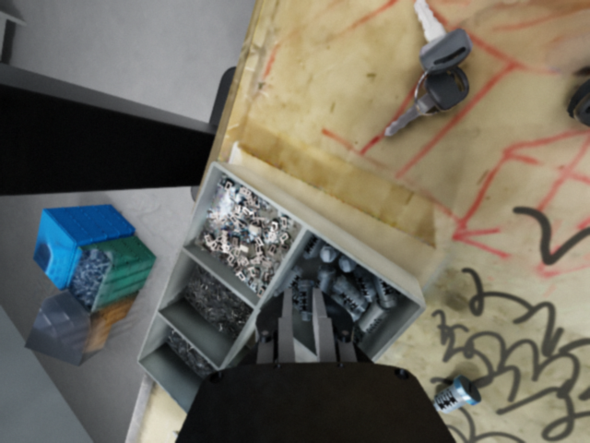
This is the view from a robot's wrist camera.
what depth is the blue crate near <53, 257> at
(in inches) Answer in a sentence. -> The blue crate near <53, 257> sits about 53.1 inches away.
what depth is the green crate near <101, 281> at
(in inches) Answer in a sentence. -> The green crate near <101, 281> sits about 49.3 inches away.
what depth is point <395, 322> at
(in inches) Answer in a sentence. -> Point <395, 322> sits about 6.2 inches away.
what depth is point <393, 168> at
(in inches) Answer in a sentence. -> Point <393, 168> sits about 6.7 inches away.
